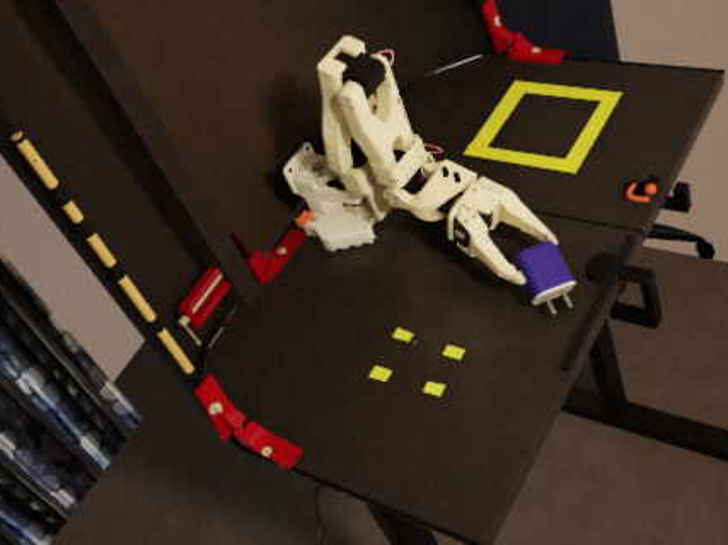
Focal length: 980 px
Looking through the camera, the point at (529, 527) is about 160.9 cm away.
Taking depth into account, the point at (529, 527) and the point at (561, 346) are 77.3 cm apart.
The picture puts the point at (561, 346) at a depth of 92.4 cm.
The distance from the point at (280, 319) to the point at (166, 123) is 24.5 cm.
